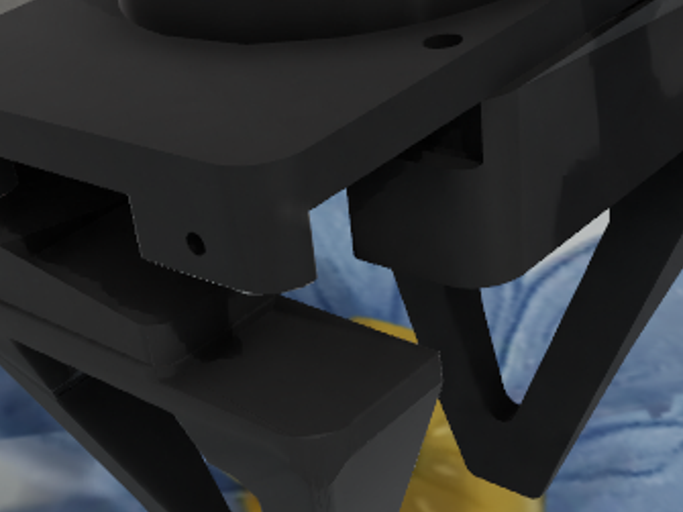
Prompt: How much more distant than point 416,362 is point 681,360?
Response: 8.2 in

Prompt: What's the distance from my viewpoint to point 255,309?
Response: 5.7 in

Prompt: i need the depth for point 172,196
Response: 4.6 in

Prompt: Give me the difference in range between point 35,468 and point 325,54, the first being farther.
Response: 5.3 in

Prompt: i need the depth for point 184,300
Response: 5.4 in

Prompt: Point 172,196 to point 681,360, how far?
Response: 9.7 in

